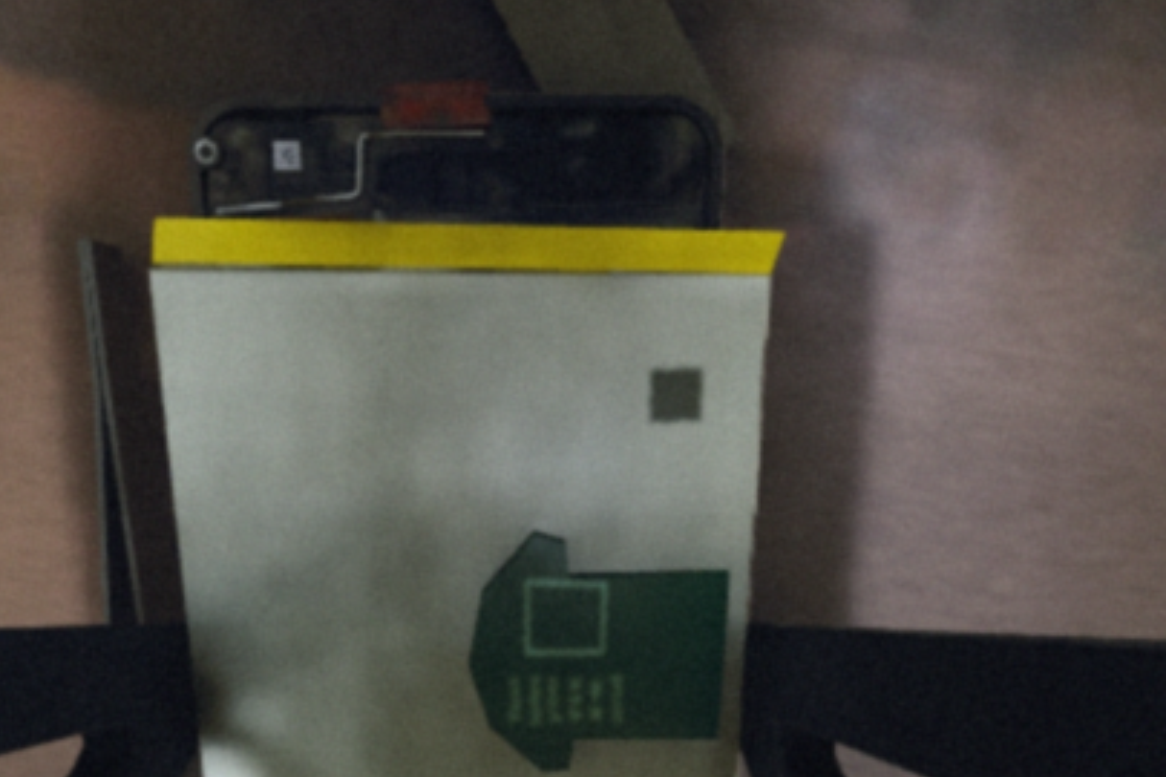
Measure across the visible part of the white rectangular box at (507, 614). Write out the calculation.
Real size: about 7.0 cm
Edge pixels: (184, 607), (747, 620)
Apparent size = sqrt((747 - 184)^2 + (620 - 607)^2) = 563 px
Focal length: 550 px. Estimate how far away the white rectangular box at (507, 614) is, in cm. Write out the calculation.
Depth = focal length * real size / apparent size = 550 * 7.0 / 563 = 6.8 cm
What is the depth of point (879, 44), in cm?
8.4
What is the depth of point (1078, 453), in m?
0.092
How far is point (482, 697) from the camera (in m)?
0.068
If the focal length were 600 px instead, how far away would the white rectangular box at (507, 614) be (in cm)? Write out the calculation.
Depth = focal length * real size / apparent size = 600 * 7.0 / 563 = 7.5 cm
